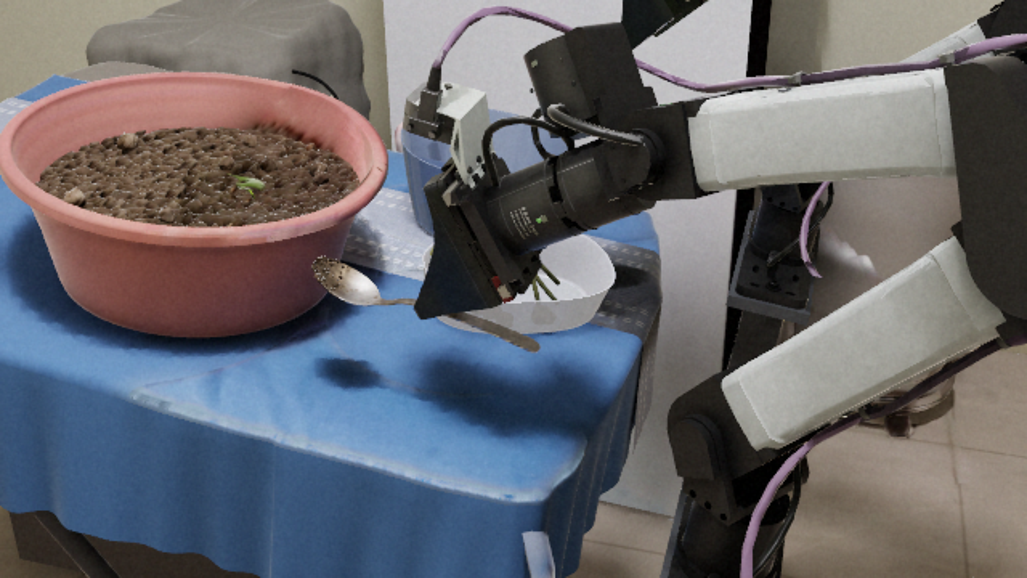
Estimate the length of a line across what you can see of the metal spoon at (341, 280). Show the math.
Real span ≈ 6.7 cm
Endpoints: (311, 265), (389, 305)
Span in the image = √((389 - 311)² + (305 - 265)²) = 88 px
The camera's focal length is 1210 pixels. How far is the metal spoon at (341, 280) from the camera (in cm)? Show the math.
Distance from the camera = focal length × real span / span in the image = 1210 × 6.7 / 88 = 92.1 cm
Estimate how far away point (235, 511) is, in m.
0.963
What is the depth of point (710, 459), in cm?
74.9
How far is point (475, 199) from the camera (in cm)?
82.7
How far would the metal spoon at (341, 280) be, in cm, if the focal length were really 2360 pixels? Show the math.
Distance from the camera = focal length × real span / span in the image = 2360 × 6.7 / 88 = 179.7 cm
